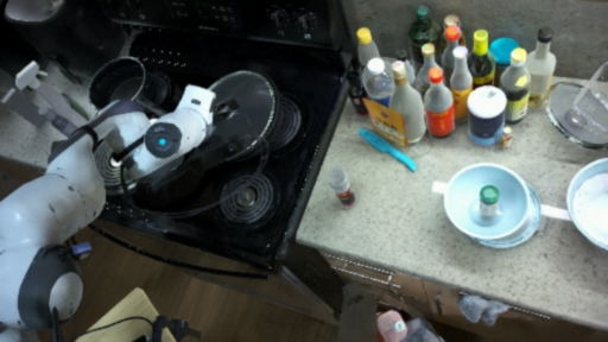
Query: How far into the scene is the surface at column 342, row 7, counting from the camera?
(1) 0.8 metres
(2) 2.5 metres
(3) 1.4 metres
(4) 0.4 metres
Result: 3
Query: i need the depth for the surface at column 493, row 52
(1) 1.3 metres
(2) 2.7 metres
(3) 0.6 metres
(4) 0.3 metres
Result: 1
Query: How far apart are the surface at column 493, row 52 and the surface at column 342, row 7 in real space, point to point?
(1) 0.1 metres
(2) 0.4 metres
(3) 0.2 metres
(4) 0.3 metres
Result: 2
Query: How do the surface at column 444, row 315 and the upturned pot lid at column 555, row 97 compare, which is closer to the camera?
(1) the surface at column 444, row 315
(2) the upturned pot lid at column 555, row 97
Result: 2
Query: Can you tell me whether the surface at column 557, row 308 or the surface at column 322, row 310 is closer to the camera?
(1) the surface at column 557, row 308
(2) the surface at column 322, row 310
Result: 1
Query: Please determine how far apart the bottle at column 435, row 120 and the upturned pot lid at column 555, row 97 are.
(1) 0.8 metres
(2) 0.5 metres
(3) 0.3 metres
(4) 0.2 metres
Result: 3
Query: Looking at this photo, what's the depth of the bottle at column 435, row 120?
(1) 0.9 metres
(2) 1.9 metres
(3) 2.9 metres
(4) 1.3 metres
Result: 4
